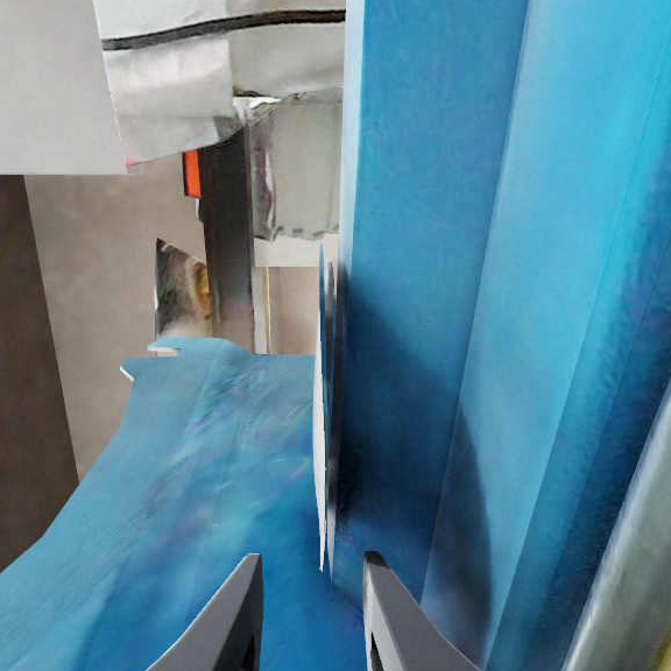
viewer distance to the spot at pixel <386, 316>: 10.1 centimetres
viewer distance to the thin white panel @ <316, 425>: 15.6 centimetres
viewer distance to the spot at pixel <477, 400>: 8.4 centimetres
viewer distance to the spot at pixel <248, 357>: 28.3 centimetres
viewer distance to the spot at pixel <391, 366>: 10.3 centimetres
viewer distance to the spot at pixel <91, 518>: 15.6 centimetres
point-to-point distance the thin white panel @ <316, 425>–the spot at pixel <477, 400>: 8.0 centimetres
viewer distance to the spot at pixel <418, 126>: 8.3 centimetres
